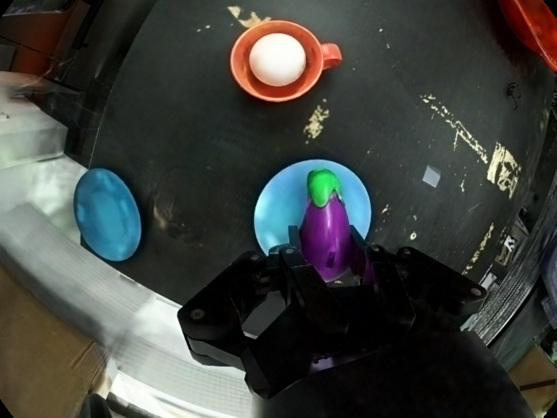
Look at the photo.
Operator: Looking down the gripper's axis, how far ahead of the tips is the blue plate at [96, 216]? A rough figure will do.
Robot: 1 in
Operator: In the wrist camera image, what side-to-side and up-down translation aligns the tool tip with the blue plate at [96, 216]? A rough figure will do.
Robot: left: 9 in; up: 0 in
